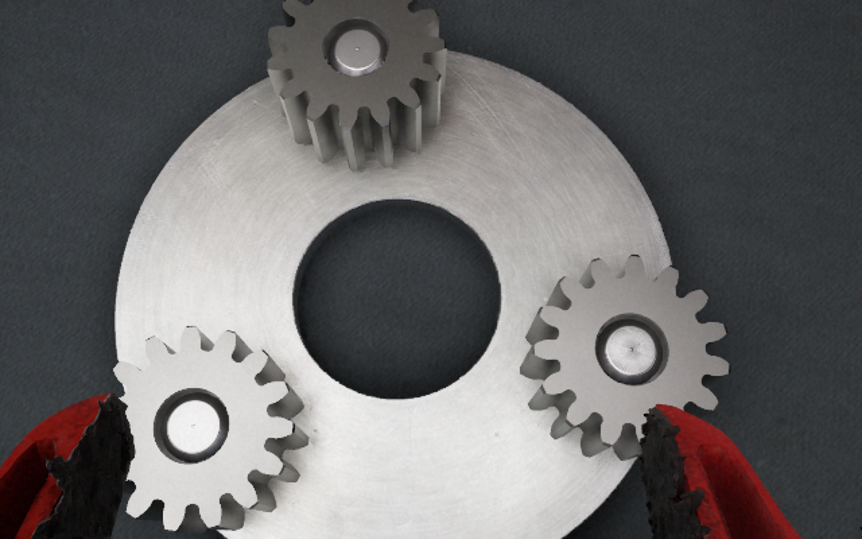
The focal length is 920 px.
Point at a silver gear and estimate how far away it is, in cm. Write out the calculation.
Pixel: (605, 406)
Opposite edges: (529, 407), (704, 306)
Size in the image = sqrt((704 - 529)^2 + (407 - 306)^2) = 202 px
True size: about 4.5 cm
Distance from the camera = focal length * true size / size in the image = 920 * 4.5 / 202 = 20.5 cm
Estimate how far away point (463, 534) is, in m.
0.209
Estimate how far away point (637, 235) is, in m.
0.230
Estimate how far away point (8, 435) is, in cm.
22.3
